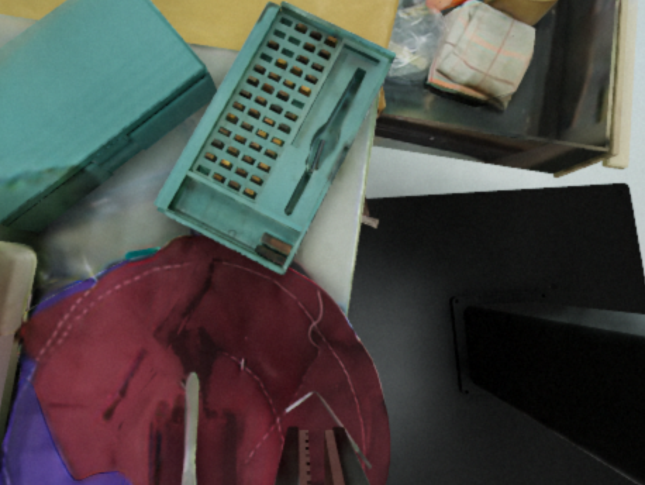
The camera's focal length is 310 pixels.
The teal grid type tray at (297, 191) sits 15.3 centimeters from the camera.
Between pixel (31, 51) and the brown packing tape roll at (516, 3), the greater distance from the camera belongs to the brown packing tape roll at (516, 3).
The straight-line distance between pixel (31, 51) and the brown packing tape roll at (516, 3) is 55.3 centimeters.
